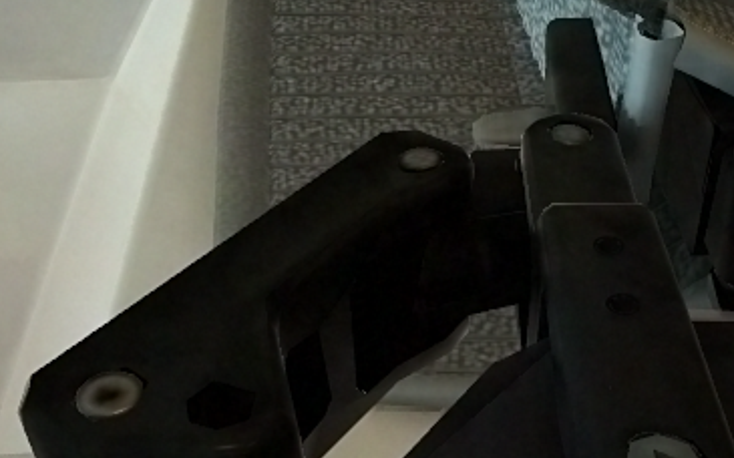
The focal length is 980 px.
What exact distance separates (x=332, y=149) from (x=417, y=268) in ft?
0.398

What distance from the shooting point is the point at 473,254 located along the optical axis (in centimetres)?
11.8

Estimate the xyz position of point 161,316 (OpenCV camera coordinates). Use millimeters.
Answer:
(-19, 8, 93)

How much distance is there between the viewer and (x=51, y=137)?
19.01 inches

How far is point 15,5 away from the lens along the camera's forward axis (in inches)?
19.45

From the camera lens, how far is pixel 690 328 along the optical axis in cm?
8.2

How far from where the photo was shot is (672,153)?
0.480ft

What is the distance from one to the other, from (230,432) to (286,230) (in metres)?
0.029

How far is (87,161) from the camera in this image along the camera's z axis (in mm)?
459

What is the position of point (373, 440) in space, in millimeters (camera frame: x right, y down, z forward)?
(1, 41, 186)

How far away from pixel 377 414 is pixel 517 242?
0.267 feet

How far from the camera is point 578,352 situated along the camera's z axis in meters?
0.080

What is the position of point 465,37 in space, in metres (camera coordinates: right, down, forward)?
(0.027, -0.053, 0.270)

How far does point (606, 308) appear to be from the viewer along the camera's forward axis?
0.084 meters

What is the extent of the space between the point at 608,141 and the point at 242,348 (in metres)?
0.053

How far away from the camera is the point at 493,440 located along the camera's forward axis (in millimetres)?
81

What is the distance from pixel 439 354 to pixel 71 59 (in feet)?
1.415
